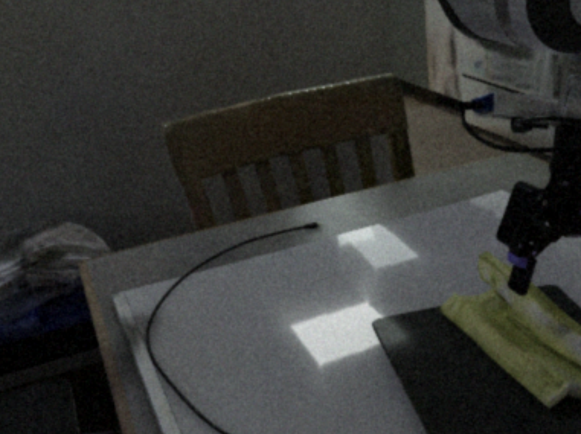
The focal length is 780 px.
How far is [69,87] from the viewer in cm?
189.2

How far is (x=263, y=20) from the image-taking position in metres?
2.00

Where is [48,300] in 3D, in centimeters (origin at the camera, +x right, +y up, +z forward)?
(-52.0, -18.0, 171.2)

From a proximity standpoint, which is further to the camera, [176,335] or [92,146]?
[92,146]

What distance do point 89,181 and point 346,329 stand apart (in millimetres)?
1264

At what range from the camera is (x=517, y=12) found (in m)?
0.61

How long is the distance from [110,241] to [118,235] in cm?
2.5

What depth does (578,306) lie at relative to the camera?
2.703ft

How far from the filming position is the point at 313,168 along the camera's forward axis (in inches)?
86.01

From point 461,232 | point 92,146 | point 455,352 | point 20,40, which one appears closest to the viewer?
point 455,352

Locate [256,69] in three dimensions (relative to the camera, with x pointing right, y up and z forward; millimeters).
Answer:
(-87, 384, 2036)

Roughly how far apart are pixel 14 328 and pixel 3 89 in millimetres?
573

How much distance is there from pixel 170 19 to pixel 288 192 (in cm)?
57.0

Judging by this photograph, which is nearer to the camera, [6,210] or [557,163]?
[557,163]

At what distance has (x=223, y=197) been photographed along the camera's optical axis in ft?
6.96

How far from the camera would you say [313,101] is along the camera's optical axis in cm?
135.5

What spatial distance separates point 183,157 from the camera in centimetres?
127.2
